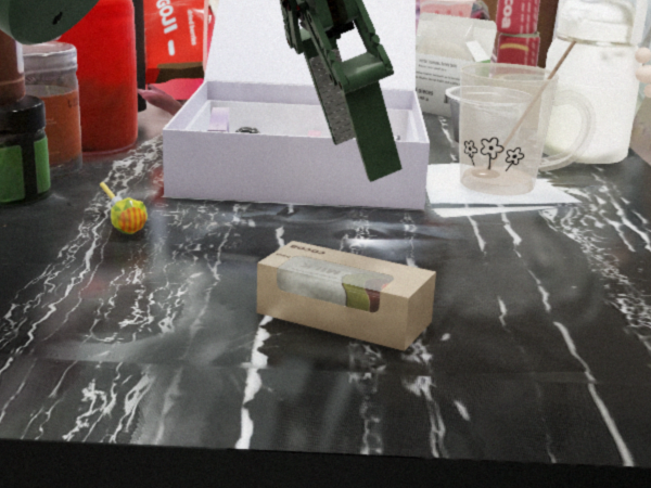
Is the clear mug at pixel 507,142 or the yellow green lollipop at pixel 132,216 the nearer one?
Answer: the yellow green lollipop
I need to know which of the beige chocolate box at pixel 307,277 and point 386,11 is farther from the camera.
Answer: point 386,11
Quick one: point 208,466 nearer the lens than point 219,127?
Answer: yes
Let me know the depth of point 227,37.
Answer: 1009 mm
